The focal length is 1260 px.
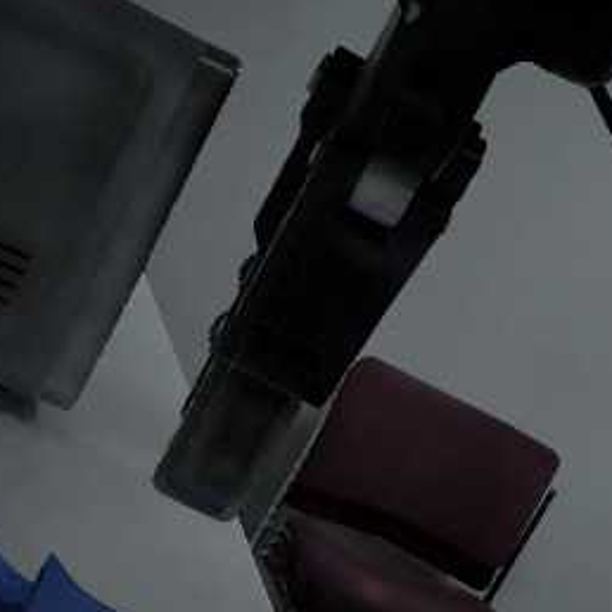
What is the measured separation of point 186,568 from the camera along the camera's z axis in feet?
2.231

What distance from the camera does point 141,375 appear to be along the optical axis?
104.4 centimetres

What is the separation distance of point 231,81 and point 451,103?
536 mm

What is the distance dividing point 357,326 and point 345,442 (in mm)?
2056

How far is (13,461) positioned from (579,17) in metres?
0.532

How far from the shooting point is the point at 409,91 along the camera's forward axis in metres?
0.249

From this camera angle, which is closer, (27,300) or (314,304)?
(314,304)

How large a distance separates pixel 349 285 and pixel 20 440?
0.549 metres

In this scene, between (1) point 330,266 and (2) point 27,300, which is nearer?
(1) point 330,266

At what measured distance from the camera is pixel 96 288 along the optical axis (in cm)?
77.9

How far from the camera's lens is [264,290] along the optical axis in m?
0.244

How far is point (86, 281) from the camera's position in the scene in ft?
2.543

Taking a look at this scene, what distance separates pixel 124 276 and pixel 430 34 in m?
0.555

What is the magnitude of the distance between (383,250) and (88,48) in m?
0.542

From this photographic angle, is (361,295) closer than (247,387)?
Yes

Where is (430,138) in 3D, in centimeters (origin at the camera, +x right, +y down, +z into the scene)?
(2.4, -3.2, 24.2)

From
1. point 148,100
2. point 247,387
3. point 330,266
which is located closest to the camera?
point 330,266

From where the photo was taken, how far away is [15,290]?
761 millimetres

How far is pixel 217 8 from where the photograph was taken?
2233 millimetres

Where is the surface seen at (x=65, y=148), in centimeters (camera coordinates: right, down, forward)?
(-14.0, -9.2, 74.8)

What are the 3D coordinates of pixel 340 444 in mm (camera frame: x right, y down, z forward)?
(63, 253, 2283)

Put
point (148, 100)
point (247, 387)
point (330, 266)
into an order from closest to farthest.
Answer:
point (330, 266) < point (247, 387) < point (148, 100)

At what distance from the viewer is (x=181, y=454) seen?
28.9 centimetres
